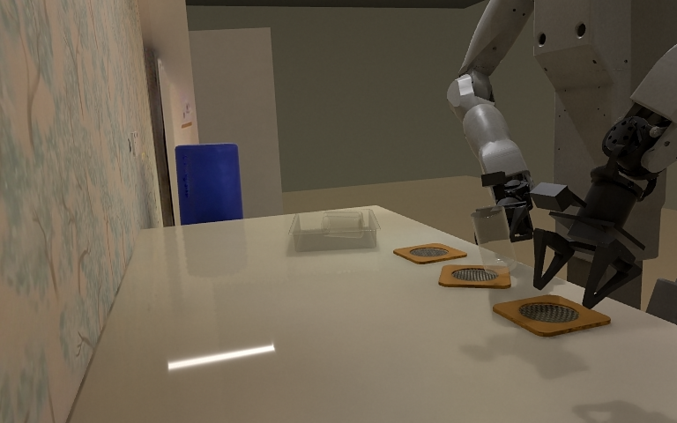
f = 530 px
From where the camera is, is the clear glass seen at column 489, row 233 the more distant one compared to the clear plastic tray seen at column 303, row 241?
nope
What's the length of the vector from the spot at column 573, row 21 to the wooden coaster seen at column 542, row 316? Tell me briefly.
61.2 centimetres or so.
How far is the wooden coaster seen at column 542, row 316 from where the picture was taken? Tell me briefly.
About 90.4 centimetres.
